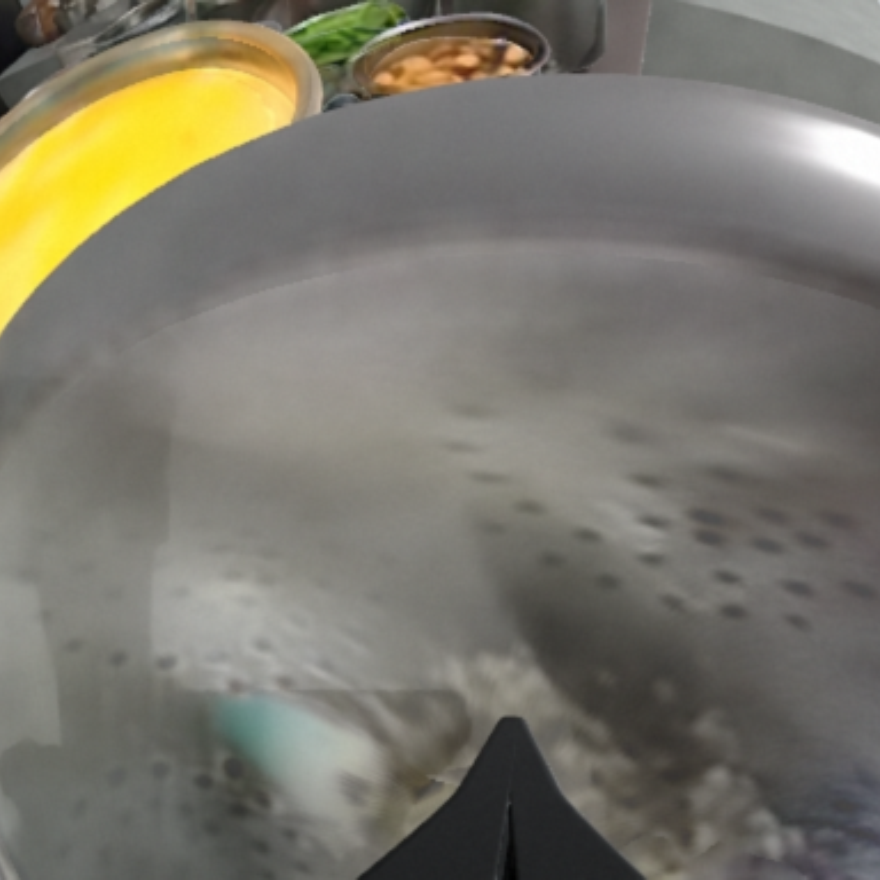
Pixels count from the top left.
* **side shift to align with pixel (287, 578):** Left: 4.6 centimeters
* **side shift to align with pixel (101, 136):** Left: 14.3 centimeters
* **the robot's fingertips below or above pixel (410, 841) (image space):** Above
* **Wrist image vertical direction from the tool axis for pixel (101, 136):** Up
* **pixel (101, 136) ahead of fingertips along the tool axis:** 6.4 centimeters
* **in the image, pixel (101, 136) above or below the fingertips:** Above
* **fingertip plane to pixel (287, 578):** 1.0 centimeters
